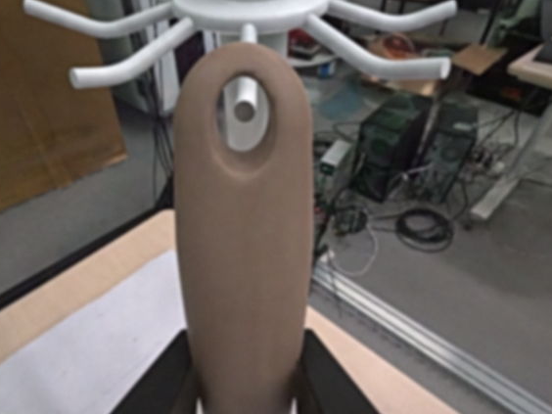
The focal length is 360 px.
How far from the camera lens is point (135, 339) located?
0.455 meters

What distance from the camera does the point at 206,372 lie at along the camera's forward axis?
6.5cm

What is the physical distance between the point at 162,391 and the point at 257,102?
0.078 m

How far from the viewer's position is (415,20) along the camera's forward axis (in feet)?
0.331

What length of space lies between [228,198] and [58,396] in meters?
0.487

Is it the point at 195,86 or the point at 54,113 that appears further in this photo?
the point at 54,113

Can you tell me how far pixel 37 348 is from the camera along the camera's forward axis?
1.437ft

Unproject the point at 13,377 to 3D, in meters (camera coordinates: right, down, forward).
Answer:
(-0.333, 0.215, 0.408)

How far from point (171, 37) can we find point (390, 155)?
1513mm

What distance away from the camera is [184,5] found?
0.284ft

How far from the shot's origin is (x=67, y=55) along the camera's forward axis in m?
1.515

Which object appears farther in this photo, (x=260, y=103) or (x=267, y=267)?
(x=260, y=103)

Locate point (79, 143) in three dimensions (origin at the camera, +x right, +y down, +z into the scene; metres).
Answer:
(-0.952, -0.300, 1.665)

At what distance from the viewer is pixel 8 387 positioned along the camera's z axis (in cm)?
39.9

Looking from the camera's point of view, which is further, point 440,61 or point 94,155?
point 94,155

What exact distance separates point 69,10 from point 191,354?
6.036 ft

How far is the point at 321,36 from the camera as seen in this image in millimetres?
85
